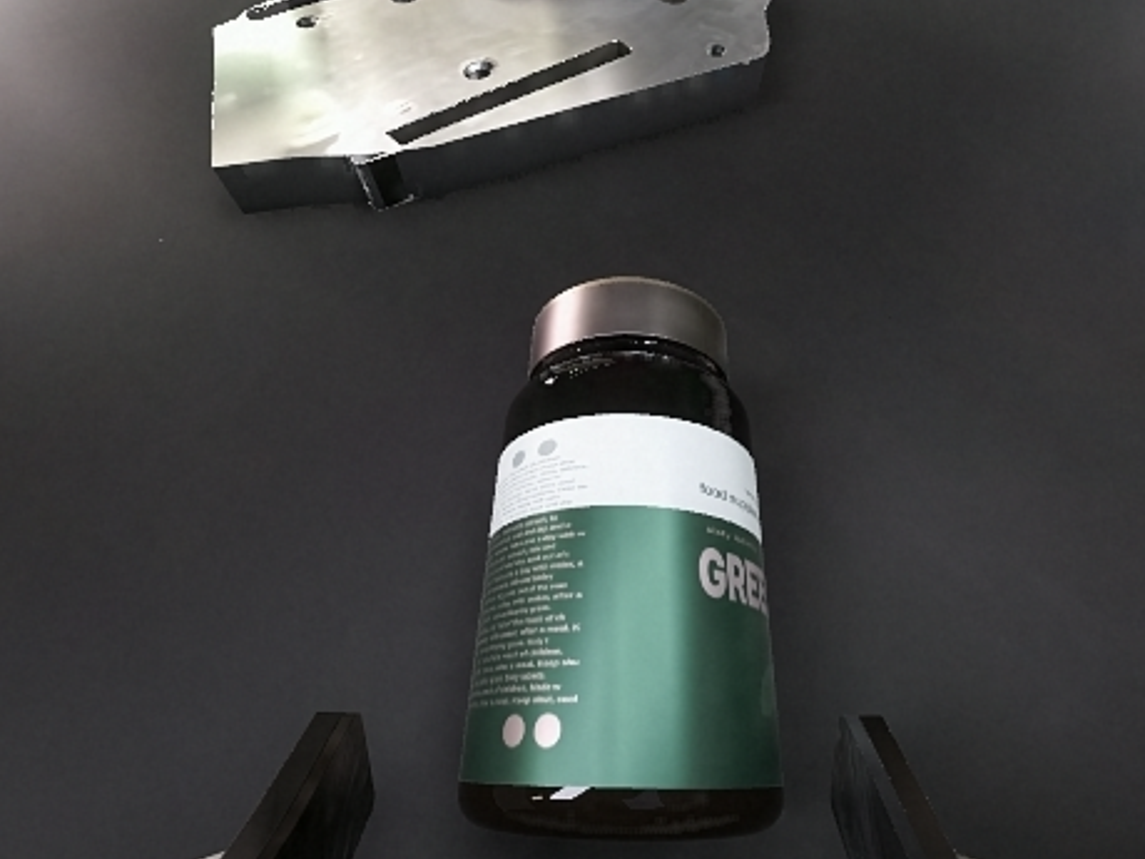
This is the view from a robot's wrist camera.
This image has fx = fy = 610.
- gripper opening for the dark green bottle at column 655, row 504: 2.3 inches
